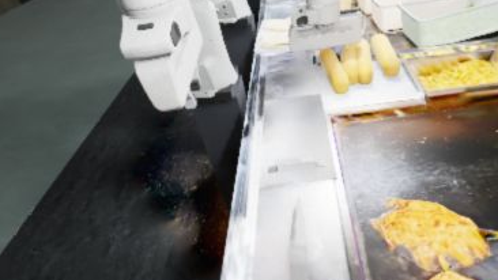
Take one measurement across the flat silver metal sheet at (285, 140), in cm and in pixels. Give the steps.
Real size ~ 14.6 cm
Opposite edges: (261, 143), (329, 136)
Size in the image = sqrt((329 - 261)**2 + (143 - 136)**2) = 68 px
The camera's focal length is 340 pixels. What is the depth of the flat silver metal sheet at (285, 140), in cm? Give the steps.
Depth = focal length * real size / size in the image = 340 * 14.6 / 68 = 73.0 cm
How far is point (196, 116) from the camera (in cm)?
102.1
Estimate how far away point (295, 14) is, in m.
0.897
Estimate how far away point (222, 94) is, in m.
0.958
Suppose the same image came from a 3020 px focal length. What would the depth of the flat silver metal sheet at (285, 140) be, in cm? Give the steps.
Depth = focal length * real size / size in the image = 3020 * 14.6 / 68 = 648.4 cm
